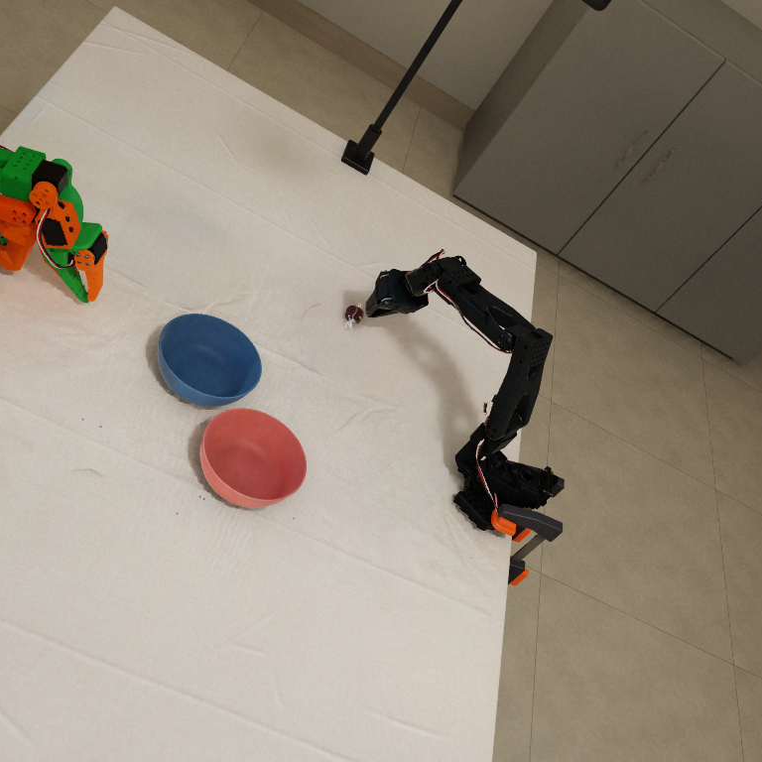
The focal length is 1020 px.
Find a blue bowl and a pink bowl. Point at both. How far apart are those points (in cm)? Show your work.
Blue bowl: pixel (190, 341), depth ≈ 125.9 cm
Pink bowl: pixel (258, 461), depth ≈ 121.0 cm
Difference in the image plane ≈ 17.1 cm
Depth difference = 125.9 - 121.0 = 4.9 cm
Total distance = sqrt(difference in the image plane^2 + depth difference^2) = sqrt(17.1^2 + 4.9^2) = 17.8 cm
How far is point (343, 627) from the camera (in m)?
1.137
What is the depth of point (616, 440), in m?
2.941
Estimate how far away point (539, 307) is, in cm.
314.8
